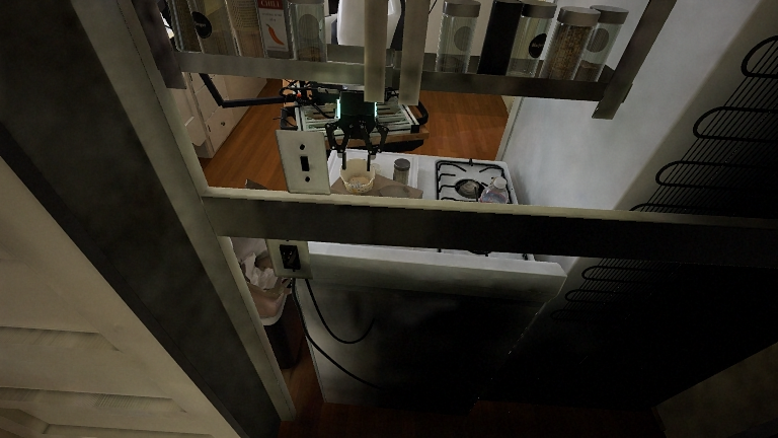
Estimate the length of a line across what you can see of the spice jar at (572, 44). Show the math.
True size ≈ 4.3 cm
Opposite edges: (551, 38), (585, 49)
Apparent size = sqrt((585 - 551)^2 + (49 - 38)^2) = 36 px
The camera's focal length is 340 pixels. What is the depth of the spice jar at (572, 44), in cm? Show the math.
Distance from the camera = focal length * true size / apparent size = 340 * 4.3 / 36 = 40.6 cm
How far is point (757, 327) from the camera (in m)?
0.930
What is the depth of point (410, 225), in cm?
60.0
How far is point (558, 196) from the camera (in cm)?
87.2
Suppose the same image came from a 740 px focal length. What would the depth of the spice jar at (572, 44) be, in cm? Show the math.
Distance from the camera = focal length * true size / apparent size = 740 * 4.3 / 36 = 88.4 cm
